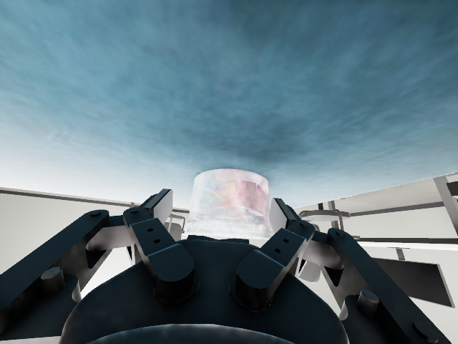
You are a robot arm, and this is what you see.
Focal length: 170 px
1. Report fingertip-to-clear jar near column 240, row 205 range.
Distance from the claw tips to the clear jar near column 240, row 205 is estimated at 0.021 m.
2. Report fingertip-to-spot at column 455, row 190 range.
Distance from the claw tips to the spot at column 455, row 190 is estimated at 0.250 m.
